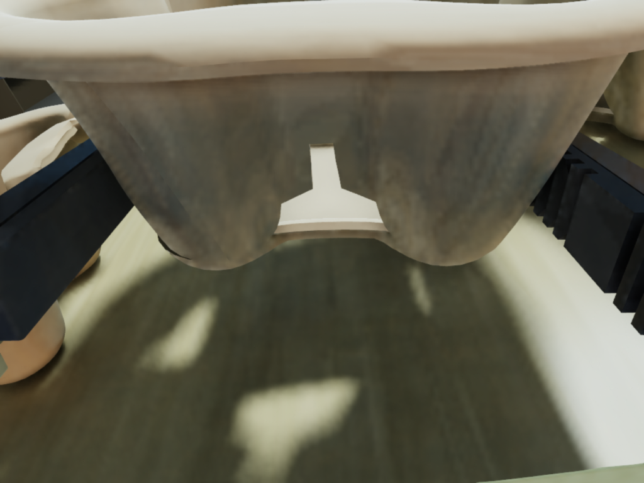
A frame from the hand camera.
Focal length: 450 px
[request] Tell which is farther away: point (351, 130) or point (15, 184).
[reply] Point (15, 184).
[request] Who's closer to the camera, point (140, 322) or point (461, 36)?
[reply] Point (461, 36).
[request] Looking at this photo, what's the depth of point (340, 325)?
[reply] 10.4 centimetres.
